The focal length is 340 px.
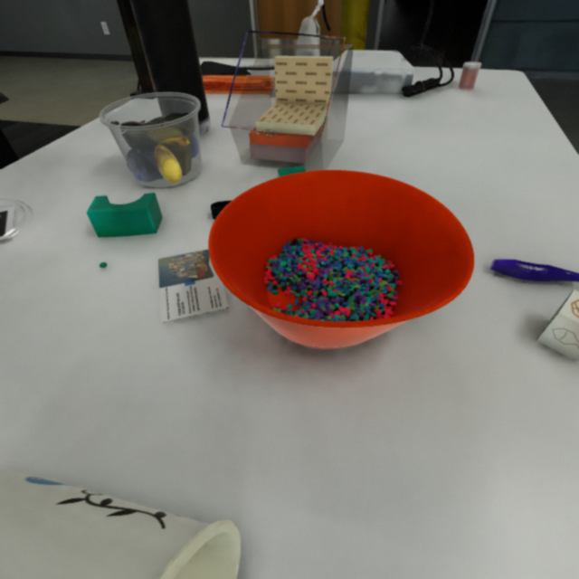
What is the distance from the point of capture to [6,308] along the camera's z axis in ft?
0.94

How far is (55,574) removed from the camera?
103 mm

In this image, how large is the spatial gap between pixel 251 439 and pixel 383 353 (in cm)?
10.8

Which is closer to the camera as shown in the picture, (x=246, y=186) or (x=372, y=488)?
(x=372, y=488)

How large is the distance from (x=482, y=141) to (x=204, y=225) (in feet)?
1.38

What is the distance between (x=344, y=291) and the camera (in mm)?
262

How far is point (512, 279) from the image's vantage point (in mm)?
293

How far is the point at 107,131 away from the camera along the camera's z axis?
1.845ft

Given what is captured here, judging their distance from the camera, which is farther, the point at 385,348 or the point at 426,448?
the point at 385,348

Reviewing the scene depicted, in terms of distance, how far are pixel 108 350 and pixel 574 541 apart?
11.72 inches

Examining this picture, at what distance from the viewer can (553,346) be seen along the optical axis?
0.24 m

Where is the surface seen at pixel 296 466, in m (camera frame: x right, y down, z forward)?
(0.004, 0.100, 0.193)

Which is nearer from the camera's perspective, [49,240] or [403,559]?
[403,559]

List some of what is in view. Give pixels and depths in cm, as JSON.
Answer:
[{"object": "clear plastic container", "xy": [290, 112], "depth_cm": 38.1}, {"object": "printed paper card", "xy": [177, 284], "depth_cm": 29.7}, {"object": "clear tub", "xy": [147, 148], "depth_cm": 37.9}, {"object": "beads", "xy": [322, 282], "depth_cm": 27.0}, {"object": "orange bowl", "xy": [372, 208], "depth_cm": 29.5}]

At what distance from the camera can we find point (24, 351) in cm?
25.4

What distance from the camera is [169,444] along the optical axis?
203mm

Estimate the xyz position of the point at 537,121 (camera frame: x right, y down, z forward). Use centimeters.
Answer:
(39.4, -26.6, 53.9)

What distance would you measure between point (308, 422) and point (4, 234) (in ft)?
1.22
